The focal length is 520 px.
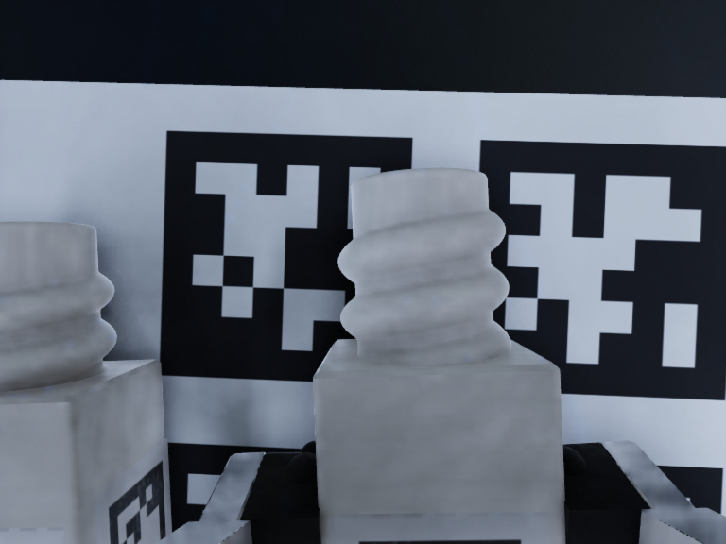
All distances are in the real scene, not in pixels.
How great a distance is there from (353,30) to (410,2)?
1.2cm

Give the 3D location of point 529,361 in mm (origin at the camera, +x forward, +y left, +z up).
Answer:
(65, -21, -11)

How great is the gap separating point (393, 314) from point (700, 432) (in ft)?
0.238

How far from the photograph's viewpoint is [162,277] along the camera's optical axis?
4.01 inches

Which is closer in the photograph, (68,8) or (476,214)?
(476,214)

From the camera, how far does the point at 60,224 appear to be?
82 mm

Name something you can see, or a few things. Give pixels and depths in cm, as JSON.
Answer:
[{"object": "white block", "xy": [442, 448], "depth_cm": 6.3}]

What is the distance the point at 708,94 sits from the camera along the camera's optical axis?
9.9 cm

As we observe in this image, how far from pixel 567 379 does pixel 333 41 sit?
0.079 metres

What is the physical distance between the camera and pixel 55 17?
0.102 metres

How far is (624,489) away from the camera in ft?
0.211

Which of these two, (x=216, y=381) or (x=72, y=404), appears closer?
(x=72, y=404)

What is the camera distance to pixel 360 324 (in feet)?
0.231

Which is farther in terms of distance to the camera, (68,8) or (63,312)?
(68,8)

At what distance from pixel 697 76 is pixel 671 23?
1.1 centimetres

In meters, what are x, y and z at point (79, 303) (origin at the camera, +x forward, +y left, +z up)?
(0.082, 0.044, -0.005)

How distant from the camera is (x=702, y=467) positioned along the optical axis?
0.325ft

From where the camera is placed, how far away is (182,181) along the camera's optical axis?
10.2cm
